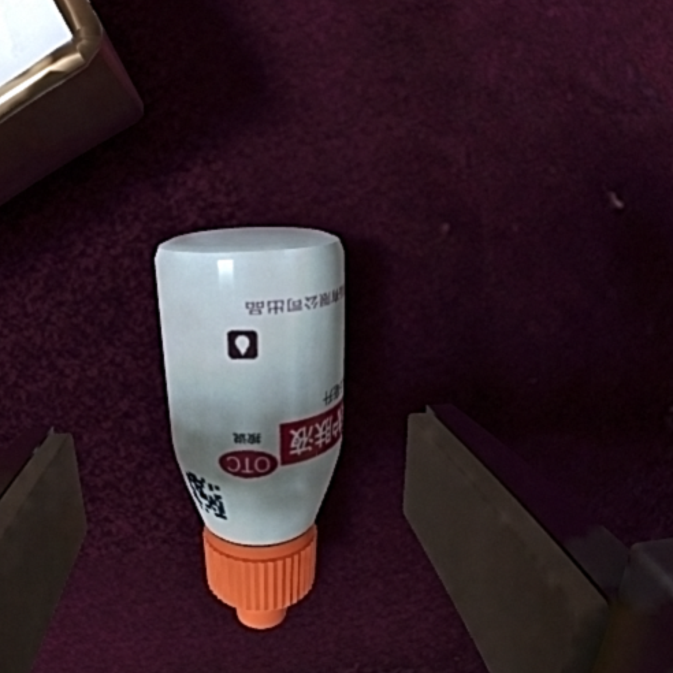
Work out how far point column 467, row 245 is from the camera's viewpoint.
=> ~109mm
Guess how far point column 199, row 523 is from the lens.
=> ~117mm
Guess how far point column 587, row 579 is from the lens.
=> ~42mm
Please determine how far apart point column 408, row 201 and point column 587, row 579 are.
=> ~78mm
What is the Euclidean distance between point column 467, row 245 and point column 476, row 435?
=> ~47mm
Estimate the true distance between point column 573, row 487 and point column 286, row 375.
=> ~73mm
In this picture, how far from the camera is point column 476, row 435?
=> ~72mm
